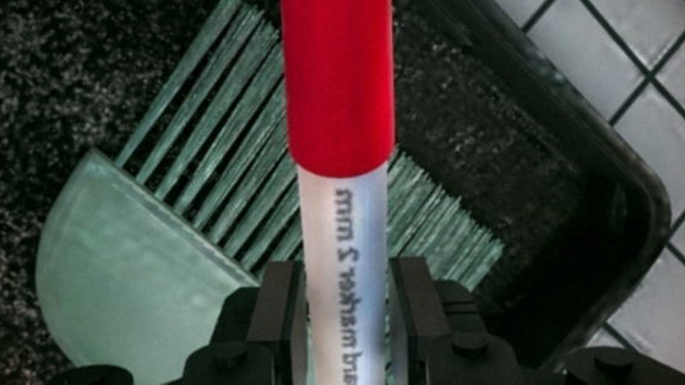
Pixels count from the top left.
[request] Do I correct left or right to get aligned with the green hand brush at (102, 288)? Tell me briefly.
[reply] That's left.
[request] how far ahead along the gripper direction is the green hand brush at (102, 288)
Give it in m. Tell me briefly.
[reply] Close to 0.081m.
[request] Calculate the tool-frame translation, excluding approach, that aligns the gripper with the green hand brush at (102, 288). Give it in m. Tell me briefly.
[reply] Go 0.069m to the left and 0.026m down.
